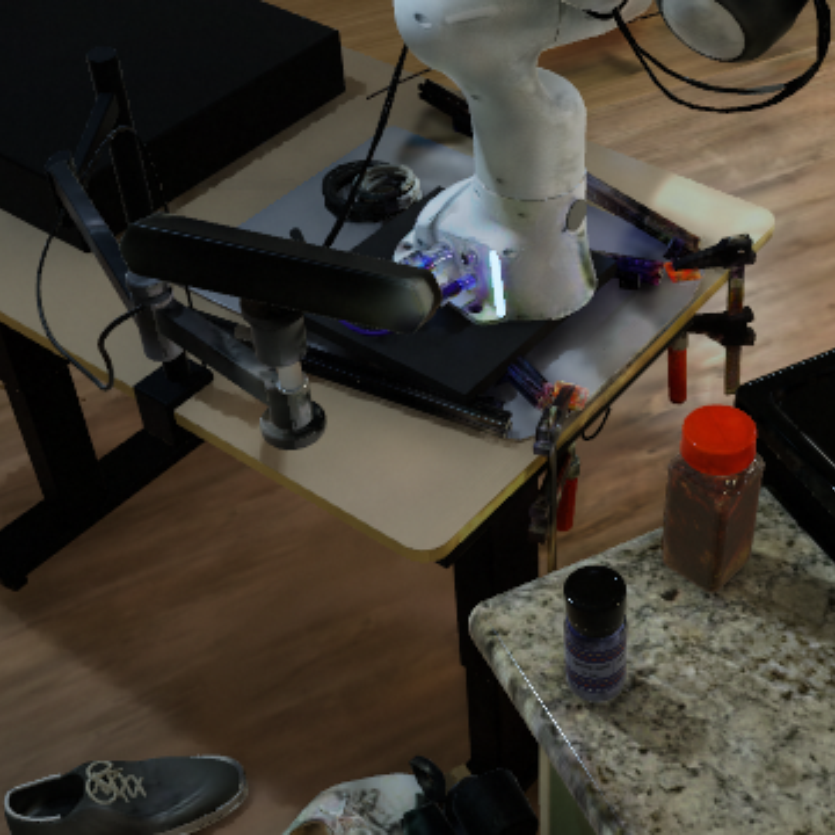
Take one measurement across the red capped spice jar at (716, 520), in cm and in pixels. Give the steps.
Physical size ≈ 7.4 cm
Endpoints: (663, 515), (755, 525)
Apparent size = √((755 − 663)² + (525 − 515)²) = 93 px
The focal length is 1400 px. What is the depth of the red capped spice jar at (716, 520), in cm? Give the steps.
Depth = focal length × physical size / apparent size = 1400 × 7.4 / 93 = 111.4 cm
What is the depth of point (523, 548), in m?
1.558
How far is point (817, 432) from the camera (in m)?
1.179
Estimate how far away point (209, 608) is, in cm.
217.7
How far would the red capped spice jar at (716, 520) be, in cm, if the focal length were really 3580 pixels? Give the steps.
Depth = focal length × physical size / apparent size = 3580 × 7.4 / 93 = 284.9 cm
